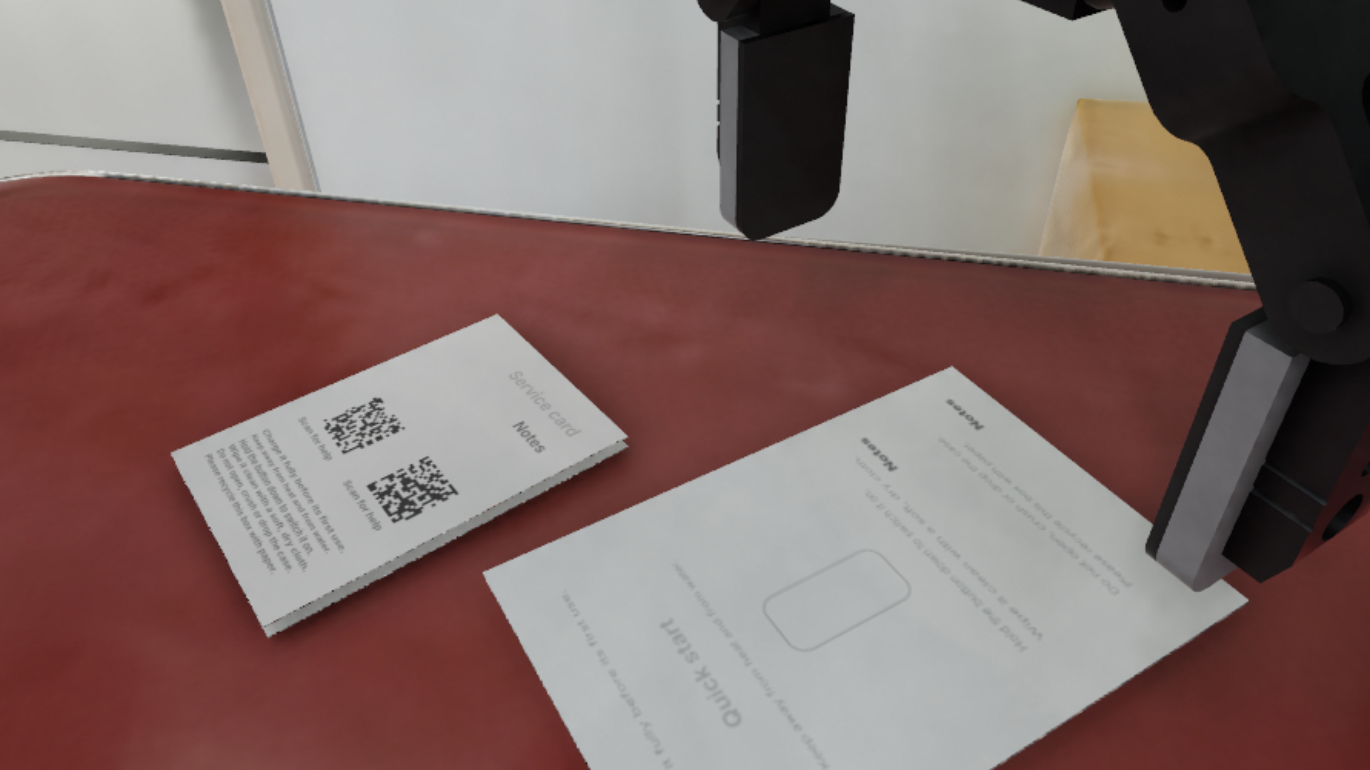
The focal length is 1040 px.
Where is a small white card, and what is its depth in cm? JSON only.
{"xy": [352, 463], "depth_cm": 19.3}
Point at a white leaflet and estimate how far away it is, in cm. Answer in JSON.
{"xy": [744, 673], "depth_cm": 15.9}
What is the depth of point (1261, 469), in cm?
11.1
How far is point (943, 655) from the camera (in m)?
0.161
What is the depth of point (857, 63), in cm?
137.6
